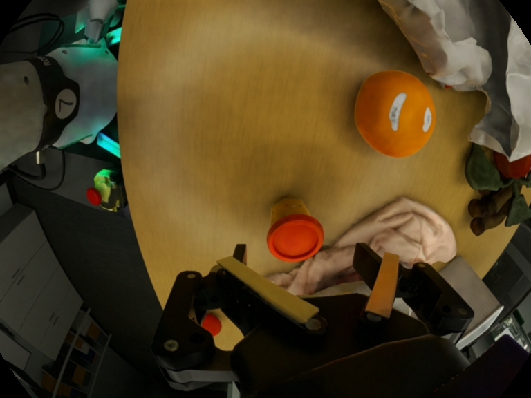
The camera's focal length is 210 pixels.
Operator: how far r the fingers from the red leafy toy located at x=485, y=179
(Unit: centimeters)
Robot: 27.7 cm
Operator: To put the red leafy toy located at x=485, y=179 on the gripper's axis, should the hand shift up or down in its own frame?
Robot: up
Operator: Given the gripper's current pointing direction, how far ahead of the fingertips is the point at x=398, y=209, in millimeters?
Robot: 57 mm
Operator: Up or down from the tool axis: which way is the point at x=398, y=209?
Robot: up
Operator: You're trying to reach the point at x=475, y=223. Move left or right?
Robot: right
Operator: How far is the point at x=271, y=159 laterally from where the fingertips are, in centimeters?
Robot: left: 2.2 cm
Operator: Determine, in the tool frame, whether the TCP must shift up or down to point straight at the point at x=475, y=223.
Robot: down
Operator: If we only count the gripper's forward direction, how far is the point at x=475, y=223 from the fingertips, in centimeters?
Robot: 5.0 cm
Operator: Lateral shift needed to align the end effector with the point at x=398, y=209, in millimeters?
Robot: right: 133 mm
